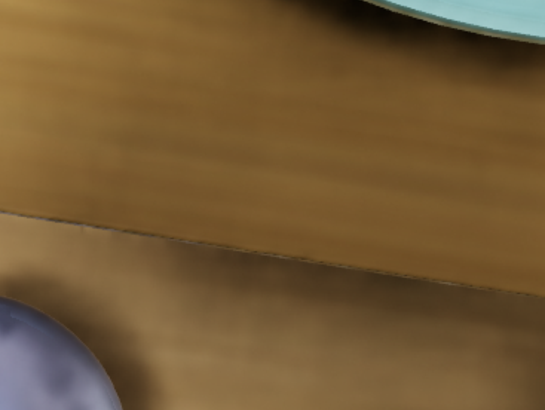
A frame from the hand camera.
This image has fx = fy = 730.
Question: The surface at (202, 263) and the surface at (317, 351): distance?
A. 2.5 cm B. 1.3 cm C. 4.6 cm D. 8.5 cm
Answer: C

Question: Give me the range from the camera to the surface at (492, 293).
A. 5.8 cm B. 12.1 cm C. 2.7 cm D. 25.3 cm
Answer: D

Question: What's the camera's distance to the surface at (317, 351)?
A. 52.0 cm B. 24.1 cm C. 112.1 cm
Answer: B

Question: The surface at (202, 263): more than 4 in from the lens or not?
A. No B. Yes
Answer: B

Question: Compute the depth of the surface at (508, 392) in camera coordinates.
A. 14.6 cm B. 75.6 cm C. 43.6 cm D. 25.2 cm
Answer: D

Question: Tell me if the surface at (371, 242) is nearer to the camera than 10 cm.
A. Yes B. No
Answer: B

